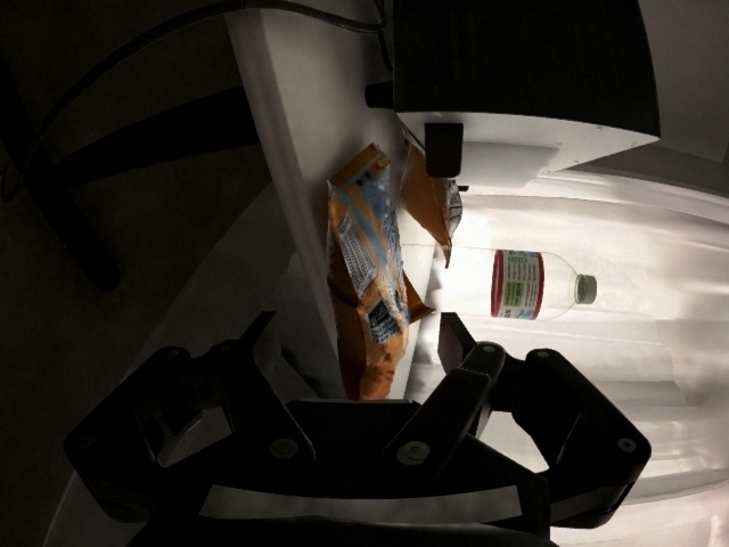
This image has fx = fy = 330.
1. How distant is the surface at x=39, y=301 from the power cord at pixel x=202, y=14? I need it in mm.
784 mm
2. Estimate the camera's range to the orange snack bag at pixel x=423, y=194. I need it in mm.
289 mm
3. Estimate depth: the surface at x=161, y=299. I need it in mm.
840 mm
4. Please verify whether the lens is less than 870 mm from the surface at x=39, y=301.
Yes
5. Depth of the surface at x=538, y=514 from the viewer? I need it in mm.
42 mm
